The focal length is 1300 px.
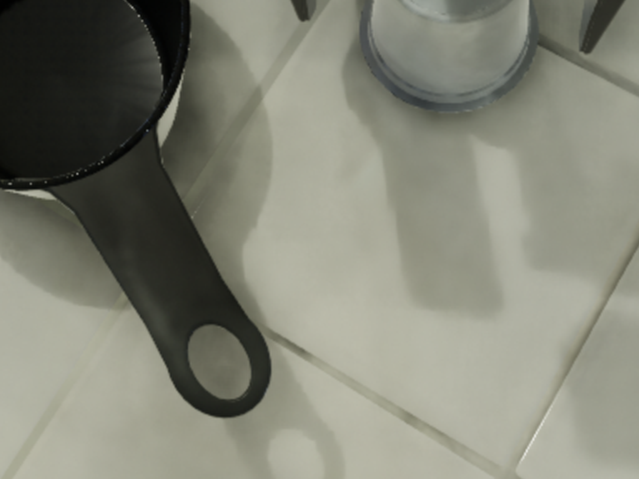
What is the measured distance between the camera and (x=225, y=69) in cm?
37.5

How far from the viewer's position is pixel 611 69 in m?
0.368

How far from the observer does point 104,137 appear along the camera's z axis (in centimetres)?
36.8

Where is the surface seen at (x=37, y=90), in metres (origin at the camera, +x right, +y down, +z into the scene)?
(-0.082, -0.043, 0.373)

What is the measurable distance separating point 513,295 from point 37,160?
139 millimetres

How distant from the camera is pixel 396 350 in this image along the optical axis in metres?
0.350

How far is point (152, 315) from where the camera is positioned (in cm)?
31.0

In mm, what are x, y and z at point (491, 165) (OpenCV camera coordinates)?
(48, -21, 362)

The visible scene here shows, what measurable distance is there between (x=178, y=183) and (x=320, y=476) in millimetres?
90

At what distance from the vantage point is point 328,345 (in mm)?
351

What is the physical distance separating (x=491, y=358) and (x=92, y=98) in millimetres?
135

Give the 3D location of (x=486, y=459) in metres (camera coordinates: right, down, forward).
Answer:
(0.043, 0.057, 0.342)

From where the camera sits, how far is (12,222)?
0.366 metres

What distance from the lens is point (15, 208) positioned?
0.367m

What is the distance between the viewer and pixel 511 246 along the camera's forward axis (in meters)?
0.356
